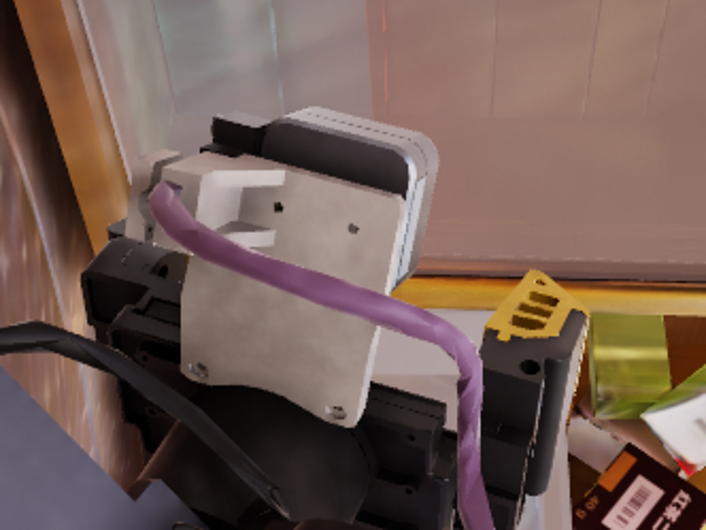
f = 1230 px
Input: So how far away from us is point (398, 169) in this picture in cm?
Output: 30.2 cm
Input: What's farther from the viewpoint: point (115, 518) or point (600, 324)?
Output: point (600, 324)
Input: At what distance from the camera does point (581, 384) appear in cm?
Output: 100.3 cm
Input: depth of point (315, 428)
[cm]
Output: 33.1 cm
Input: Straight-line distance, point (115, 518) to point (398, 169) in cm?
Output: 10.6 cm
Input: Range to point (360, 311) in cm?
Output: 23.4 cm
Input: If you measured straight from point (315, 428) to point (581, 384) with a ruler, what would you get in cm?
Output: 70.2 cm
